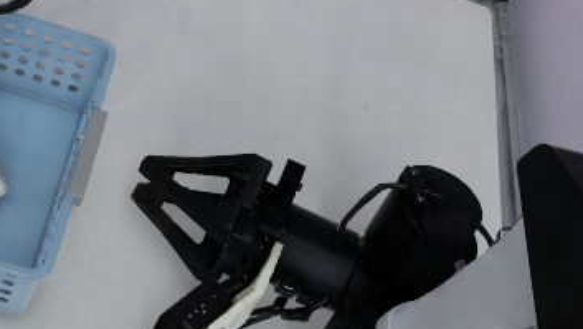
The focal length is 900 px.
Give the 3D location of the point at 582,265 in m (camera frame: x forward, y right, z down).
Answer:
(0.353, 0.109, 0.038)

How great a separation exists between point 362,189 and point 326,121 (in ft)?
0.242

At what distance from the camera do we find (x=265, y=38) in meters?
0.861

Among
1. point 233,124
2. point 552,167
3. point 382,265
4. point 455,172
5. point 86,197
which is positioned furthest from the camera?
point 455,172

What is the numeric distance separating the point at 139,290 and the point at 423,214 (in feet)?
0.767

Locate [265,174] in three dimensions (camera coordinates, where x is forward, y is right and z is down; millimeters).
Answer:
(608, -18, 7)

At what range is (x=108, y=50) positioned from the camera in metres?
0.673

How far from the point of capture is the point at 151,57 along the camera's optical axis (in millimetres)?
797

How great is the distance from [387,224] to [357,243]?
0.147 feet

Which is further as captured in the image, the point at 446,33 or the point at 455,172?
the point at 446,33

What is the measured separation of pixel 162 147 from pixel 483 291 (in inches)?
14.20

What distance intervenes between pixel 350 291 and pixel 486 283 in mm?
158

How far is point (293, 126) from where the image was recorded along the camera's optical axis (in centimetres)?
81.4

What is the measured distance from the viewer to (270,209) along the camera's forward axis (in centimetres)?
57.9

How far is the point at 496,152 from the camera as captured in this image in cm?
88.9

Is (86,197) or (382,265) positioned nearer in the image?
(382,265)

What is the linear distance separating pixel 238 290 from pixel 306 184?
17.9cm

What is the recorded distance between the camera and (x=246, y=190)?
59.6 cm

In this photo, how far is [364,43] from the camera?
2.973 feet

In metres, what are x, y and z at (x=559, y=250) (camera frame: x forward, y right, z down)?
(0.369, 0.105, 0.034)

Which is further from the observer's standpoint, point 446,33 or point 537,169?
point 446,33

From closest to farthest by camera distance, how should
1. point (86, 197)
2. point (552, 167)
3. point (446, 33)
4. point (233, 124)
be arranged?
point (552, 167)
point (86, 197)
point (233, 124)
point (446, 33)

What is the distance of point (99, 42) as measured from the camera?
67.4 centimetres
